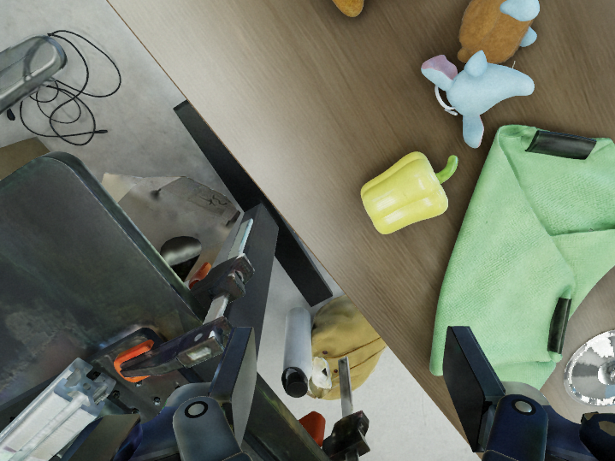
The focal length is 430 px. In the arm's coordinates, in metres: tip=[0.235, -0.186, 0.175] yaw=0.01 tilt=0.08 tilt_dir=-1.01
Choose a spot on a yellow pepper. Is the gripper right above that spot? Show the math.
Yellow pepper: pixel (413, 187)
Going straight down, the gripper lands at: (329, 186)
Gap right in the image ≈ 0.055 m
Gap up in the image ≈ 0.012 m
Image right, in the arm's axes = (cos(yaw), sin(yaw)) = (cos(0.01), sin(0.01)) = (1.000, 0.010)
Image up, in the arm's axes = (-sin(yaw), cos(yaw)) = (-0.010, 1.000)
Move = gap right · image right + gap up · image up = 0.055 · (1.000, 0.010) + 0.012 · (-0.010, 1.000) = (0.055, 0.013) m
New position = tip + move = (0.235, -0.186) + (0.055, 0.013) = (0.290, -0.173) m
Distance to move = √(0.055² + 0.013²) = 0.057 m
Lined up (within 0.02 m)? 0.057 ≥ 0.02, so no
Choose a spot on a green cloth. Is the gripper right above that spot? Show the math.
Green cloth: pixel (586, 202)
Going straight down, the gripper lands at: (329, 186)
Gap right in the image ≈ 0.205 m
Gap up in the image ≈ -0.014 m
Image right, in the arm's axes = (cos(yaw), sin(yaw)) = (cos(0.01), sin(0.01)) = (1.000, 0.010)
Image up, in the arm's axes = (-sin(yaw), cos(yaw)) = (-0.010, 1.000)
Move = gap right · image right + gap up · image up = 0.205 · (1.000, 0.010) + (-0.014) · (-0.010, 1.000) = (0.205, -0.012) m
New position = tip + move = (0.235, -0.186) + (0.205, -0.012) = (0.440, -0.198) m
Distance to move = √(0.205² + (-0.012)²) = 0.205 m
Lined up (within 0.02 m)? 0.205 ≥ 0.02, so no
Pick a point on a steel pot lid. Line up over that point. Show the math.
Steel pot lid: pixel (590, 369)
Going straight down, the gripper lands at: (329, 186)
Gap right in the image ≈ 0.253 m
Gap up in the image ≈ -0.189 m
Image right, in the arm's axes = (cos(yaw), sin(yaw)) = (cos(0.01), sin(0.01)) = (1.000, 0.010)
Image up, in the arm's axes = (-sin(yaw), cos(yaw)) = (-0.010, 1.000)
Move = gap right · image right + gap up · image up = 0.253 · (1.000, 0.010) + (-0.189) · (-0.010, 1.000) = (0.255, -0.186) m
New position = tip + move = (0.235, -0.186) + (0.255, -0.186) = (0.490, -0.372) m
Distance to move = √(0.255² + (-0.186)²) = 0.316 m
Lined up to begin with (within 0.02 m)? 0.316 ≥ 0.02, so no
